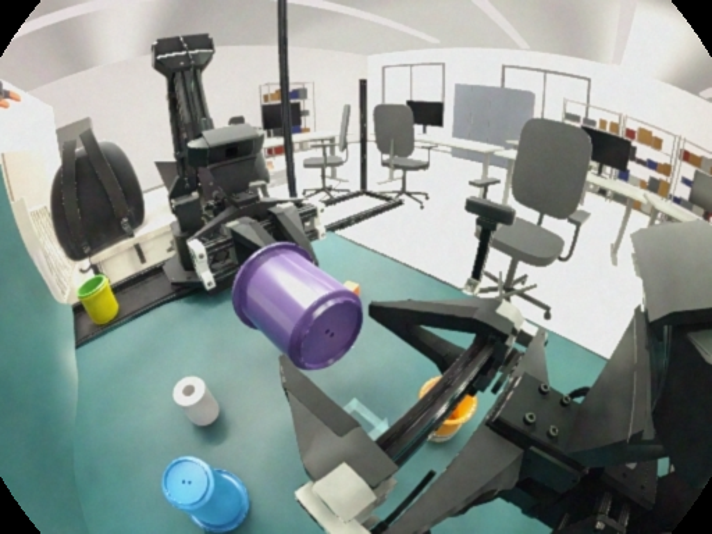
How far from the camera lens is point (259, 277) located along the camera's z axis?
181mm

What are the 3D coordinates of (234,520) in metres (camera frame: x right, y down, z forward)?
(-0.120, 0.251, 0.183)

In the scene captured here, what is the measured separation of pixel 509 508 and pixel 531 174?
1.683 m

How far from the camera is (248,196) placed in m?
0.280

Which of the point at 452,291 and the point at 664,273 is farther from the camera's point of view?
the point at 452,291

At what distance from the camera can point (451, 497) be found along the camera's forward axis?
0.212 feet

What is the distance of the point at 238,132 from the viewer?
0.843 ft

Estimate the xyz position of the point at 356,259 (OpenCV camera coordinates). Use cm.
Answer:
(0.2, -1.7, 61.8)

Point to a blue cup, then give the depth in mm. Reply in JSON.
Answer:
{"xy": [184, 488], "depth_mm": 158}

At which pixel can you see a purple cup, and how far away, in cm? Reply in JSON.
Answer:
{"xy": [298, 289], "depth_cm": 16.4}

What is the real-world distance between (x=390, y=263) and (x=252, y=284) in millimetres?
444

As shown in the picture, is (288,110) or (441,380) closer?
(441,380)

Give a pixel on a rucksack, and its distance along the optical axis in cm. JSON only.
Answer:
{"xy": [95, 199], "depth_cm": 70.4}

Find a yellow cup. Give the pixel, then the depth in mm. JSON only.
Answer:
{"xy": [82, 292], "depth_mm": 396}

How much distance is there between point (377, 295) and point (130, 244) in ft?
3.095

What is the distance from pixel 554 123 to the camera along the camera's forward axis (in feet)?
3.885

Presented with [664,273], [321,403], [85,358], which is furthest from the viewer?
[85,358]

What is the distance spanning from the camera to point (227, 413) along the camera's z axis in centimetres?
29.8

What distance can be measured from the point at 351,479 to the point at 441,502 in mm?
30

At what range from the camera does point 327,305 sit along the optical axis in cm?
15.8

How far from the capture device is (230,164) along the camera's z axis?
270 millimetres
